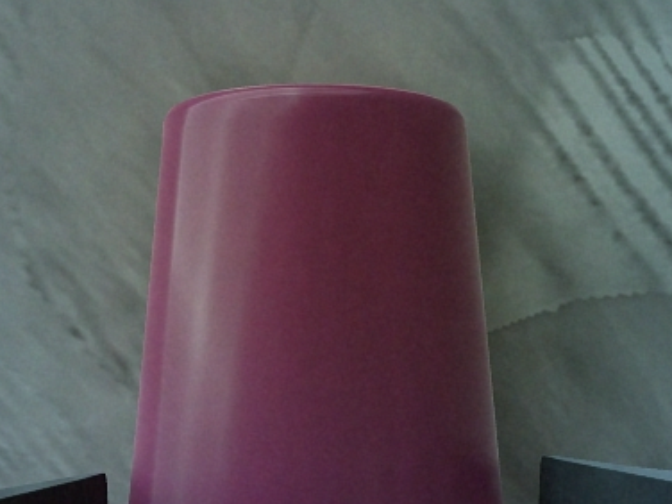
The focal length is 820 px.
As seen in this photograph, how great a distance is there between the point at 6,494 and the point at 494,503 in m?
0.085

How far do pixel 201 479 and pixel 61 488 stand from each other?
0.081 feet

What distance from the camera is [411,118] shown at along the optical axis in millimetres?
145

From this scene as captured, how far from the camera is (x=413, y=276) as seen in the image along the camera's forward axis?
0.142 metres

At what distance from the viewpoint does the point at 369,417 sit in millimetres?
136

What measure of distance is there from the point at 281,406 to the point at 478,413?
0.039 m

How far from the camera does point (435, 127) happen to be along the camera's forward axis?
0.149 metres

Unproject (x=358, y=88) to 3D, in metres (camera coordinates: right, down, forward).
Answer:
(0.004, -0.028, 0.142)

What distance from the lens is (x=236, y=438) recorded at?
0.447 ft

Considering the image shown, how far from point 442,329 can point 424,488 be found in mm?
27

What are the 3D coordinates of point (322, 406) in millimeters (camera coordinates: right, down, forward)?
(-2, 25, 135)

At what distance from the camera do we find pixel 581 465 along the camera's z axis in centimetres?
14.3

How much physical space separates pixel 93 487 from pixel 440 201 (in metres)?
0.086

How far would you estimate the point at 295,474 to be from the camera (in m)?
0.133

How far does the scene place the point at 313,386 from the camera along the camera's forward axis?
0.442 ft

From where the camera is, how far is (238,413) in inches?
5.38

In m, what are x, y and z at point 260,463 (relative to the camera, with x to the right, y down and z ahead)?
(-0.012, 0.035, 0.135)
